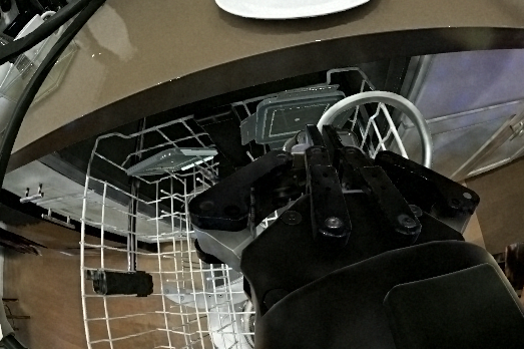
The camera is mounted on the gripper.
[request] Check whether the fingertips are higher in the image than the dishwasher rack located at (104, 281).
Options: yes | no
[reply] yes
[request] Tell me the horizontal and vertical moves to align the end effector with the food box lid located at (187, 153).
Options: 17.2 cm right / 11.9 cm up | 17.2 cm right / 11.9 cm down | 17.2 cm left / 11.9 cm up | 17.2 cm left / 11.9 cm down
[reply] 17.2 cm left / 11.9 cm down
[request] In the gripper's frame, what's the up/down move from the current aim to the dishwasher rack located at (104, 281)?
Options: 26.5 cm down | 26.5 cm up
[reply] 26.5 cm down
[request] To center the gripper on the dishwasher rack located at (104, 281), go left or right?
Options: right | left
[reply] left
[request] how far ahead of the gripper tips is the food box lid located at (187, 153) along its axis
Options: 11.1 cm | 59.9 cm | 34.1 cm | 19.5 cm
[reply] 19.5 cm
